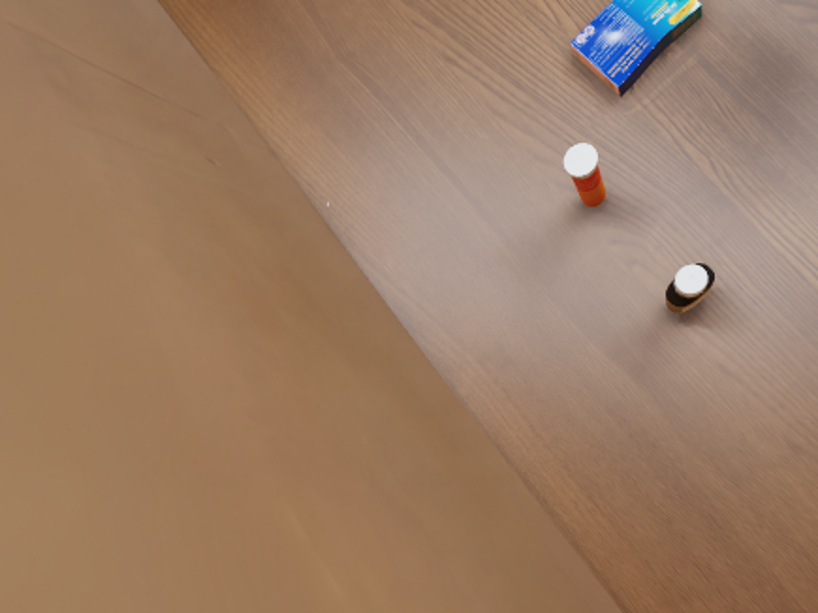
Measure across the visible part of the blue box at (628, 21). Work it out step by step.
Actual size ≈ 7.9 cm
Edge pixels: (611, 4), (661, 52)
Apparent size = √((661 - 611)² + (52 - 4)²) = 69 px
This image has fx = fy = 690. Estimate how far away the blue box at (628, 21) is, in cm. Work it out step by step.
Distance from the camera = focal length × actual size / apparent size = 690 × 7.9 / 69 = 79.0 cm
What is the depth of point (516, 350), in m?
0.860
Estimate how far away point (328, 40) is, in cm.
96.2
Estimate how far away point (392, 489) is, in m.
0.596
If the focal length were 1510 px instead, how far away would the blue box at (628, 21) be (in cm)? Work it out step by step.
Distance from the camera = focal length × actual size / apparent size = 1510 × 7.9 / 69 = 172.9 cm
